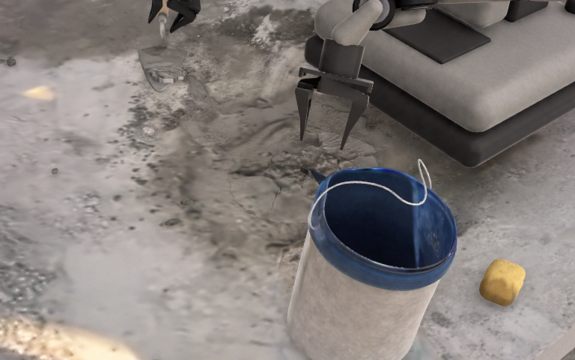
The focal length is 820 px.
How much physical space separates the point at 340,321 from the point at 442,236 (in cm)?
18.9

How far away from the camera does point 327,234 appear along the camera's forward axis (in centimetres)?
108.9

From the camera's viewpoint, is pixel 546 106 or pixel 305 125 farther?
pixel 546 106

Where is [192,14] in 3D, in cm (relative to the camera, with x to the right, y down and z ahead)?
(-21.7, -37.4, 185.1)

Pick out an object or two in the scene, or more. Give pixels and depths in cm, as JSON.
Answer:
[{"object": "hand trowel", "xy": [160, 55], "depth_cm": 187.7}, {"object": "yellow sponge", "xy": [507, 280], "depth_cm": 134.4}, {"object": "bucket", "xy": [353, 262], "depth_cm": 106.6}]

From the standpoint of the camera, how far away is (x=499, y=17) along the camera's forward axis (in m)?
1.614

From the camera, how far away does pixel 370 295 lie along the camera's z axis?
109.0 centimetres

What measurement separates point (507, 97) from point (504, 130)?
0.252 ft

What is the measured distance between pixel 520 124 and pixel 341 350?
0.635m

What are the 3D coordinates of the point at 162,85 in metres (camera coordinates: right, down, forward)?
(-0.273, -0.205, 1.784)

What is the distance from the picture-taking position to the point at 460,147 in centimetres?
151.8

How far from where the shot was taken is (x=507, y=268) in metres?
1.365

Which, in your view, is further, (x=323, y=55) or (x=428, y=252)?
(x=428, y=252)

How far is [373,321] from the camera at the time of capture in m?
1.127

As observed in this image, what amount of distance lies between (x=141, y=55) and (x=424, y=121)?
693mm

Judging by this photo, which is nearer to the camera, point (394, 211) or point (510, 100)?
point (394, 211)

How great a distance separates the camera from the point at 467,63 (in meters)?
1.545

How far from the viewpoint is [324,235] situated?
1099 millimetres
